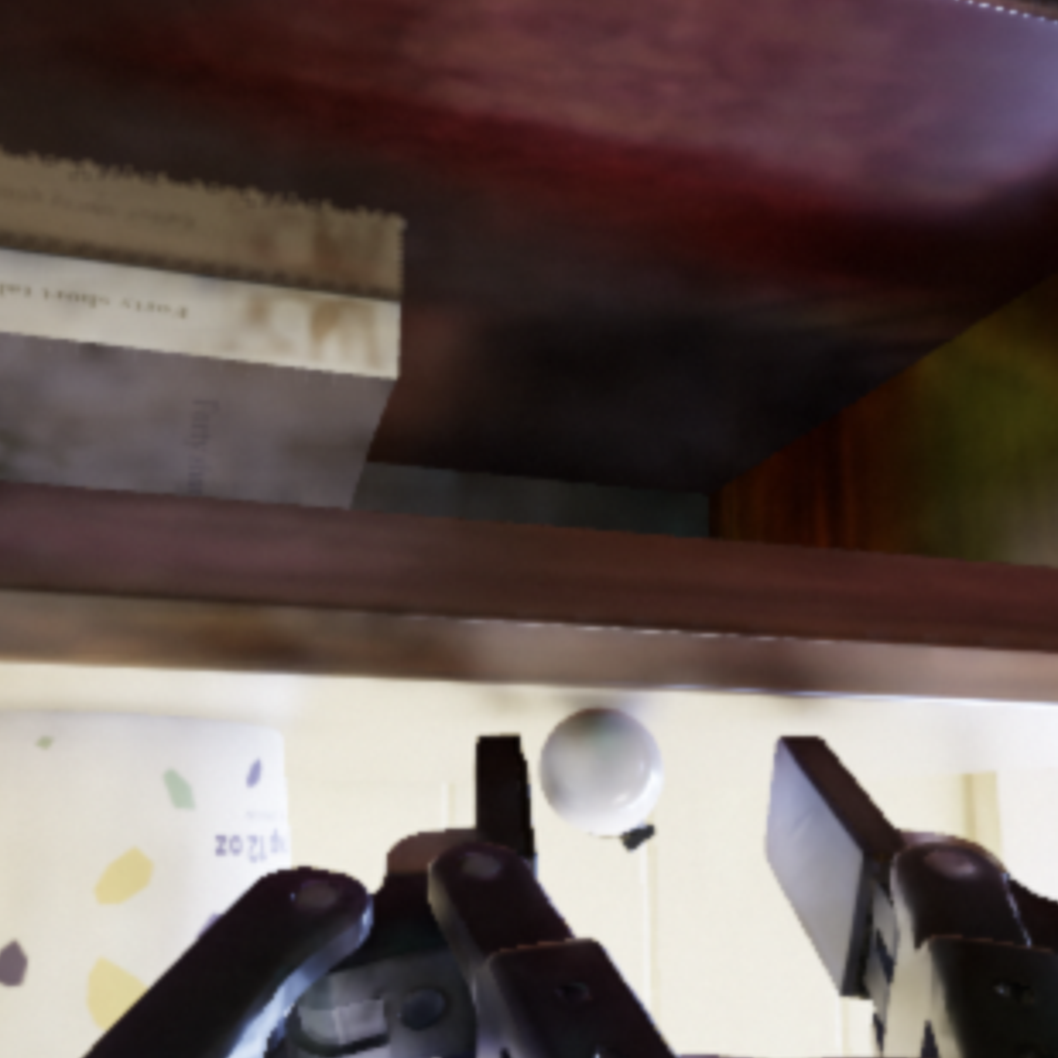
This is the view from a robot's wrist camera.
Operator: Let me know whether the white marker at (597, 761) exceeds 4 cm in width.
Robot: no
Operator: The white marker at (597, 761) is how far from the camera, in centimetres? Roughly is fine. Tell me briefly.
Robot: 14 cm.
